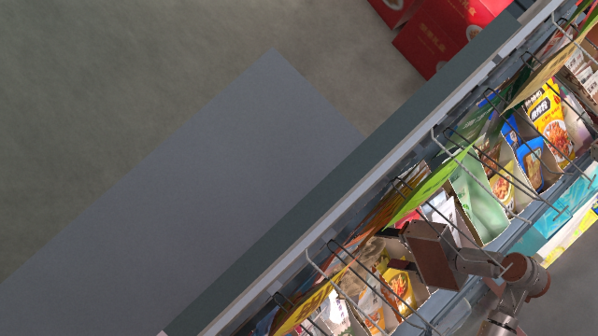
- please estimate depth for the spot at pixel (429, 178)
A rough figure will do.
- ~3.9 metres
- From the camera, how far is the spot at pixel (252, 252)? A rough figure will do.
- ~3.5 metres
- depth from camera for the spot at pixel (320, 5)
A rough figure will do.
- ~5.9 metres
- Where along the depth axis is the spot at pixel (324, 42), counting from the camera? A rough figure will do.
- ~5.9 metres
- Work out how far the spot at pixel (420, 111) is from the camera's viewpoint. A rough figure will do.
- ~3.7 metres
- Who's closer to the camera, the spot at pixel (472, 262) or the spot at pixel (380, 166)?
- The spot at pixel (380, 166)
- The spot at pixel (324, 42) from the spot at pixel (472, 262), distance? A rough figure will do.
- ~1.6 metres
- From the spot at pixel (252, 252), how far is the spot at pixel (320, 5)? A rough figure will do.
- ~2.5 metres
